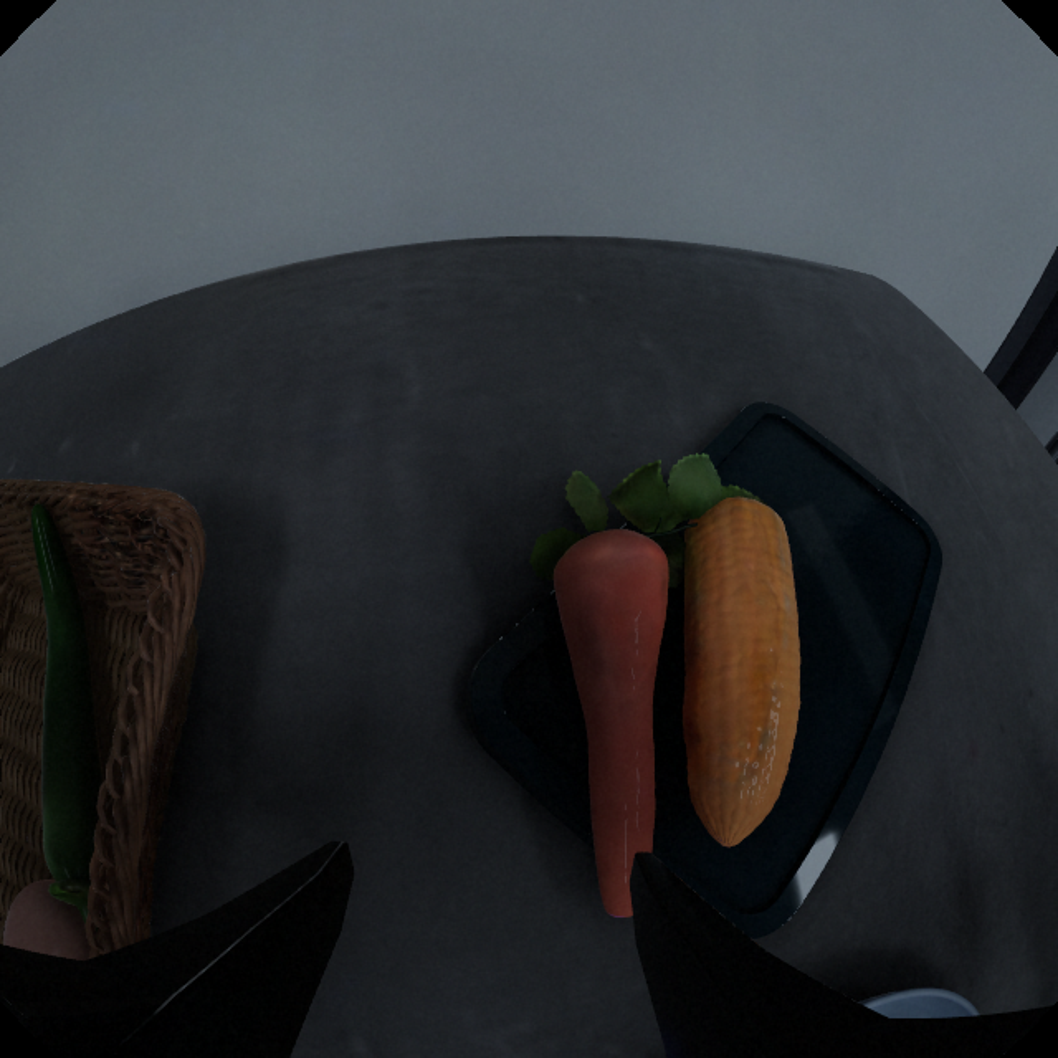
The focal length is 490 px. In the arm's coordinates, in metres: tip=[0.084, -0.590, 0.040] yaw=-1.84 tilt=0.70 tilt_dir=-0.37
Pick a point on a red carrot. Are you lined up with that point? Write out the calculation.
Red carrot: pixel (625, 652)
Going straight down, the gripper lands at: (487, 849)
Offset right in the image ≈ 0.042 m
Offset up in the image ≈ 0.062 m
Image right, in the arm's axes = (cos(yaw), sin(yaw)) = (cos(-1.84), sin(-1.84)) = (-0.266, -0.964)
Image up, in the arm's axes = (-sin(yaw), cos(yaw)) = (0.964, -0.266)
Move = offset right × image right + offset up × image up = 0.042 × (-0.266, -0.964) + 0.062 × (0.964, -0.266) = (0.049, -0.057) m
Goal = tip + move = (0.084, -0.590) + (0.049, -0.057) = (0.133, -0.647) m
Length of the move = √(0.049² + (-0.057)²) = 0.075 m
Lined up (within 0.02 m)? 0.075 ≥ 0.02, so no
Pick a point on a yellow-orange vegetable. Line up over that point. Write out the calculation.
Yellow-orange vegetable: pixel (734, 660)
Going straight down, the gripper lands at: (487, 849)
Offset right in the image ≈ 0.078 m
Offset up in the image ≈ 0.057 m
Image right, in the arm's axes = (cos(yaw), sin(yaw)) = (cos(-1.84), sin(-1.84)) = (-0.266, -0.964)
Image up, in the arm's axes = (-sin(yaw), cos(yaw)) = (0.964, -0.266)
Move = offset right × image right + offset up × image up = 0.078 × (-0.266, -0.964) + 0.057 × (0.964, -0.266) = (0.034, -0.090) m
Goal = tip + move = (0.084, -0.590) + (0.034, -0.090) = (0.118, -0.680) m
Length of the move = √(0.034² + (-0.090)²) = 0.096 m
Lined up before moving (within 0.02 m)? 0.096 ≥ 0.02, so no
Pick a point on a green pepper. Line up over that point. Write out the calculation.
Green pepper: pixel (65, 676)
Going straight down, the gripper lands at: (487, 849)
Offset right in the image ≈ -0.170 m
Offset up in the image ≈ 0.033 m
Image right, in the arm's axes = (cos(yaw), sin(yaw)) = (cos(-1.84), sin(-1.84)) = (-0.266, -0.964)
Image up, in the arm's axes = (-sin(yaw), cos(yaw)) = (0.964, -0.266)
Move = offset right × image right + offset up × image up = -0.170 × (-0.266, -0.964) + 0.033 × (0.964, -0.266) = (0.077, 0.155) m
Goal = tip + move = (0.084, -0.590) + (0.077, 0.155) = (0.161, -0.435) m
Length of the move = √(0.077² + 0.155²) = 0.173 m
Lined up before moving (within 0.02 m)? 0.173 ≥ 0.02, so no
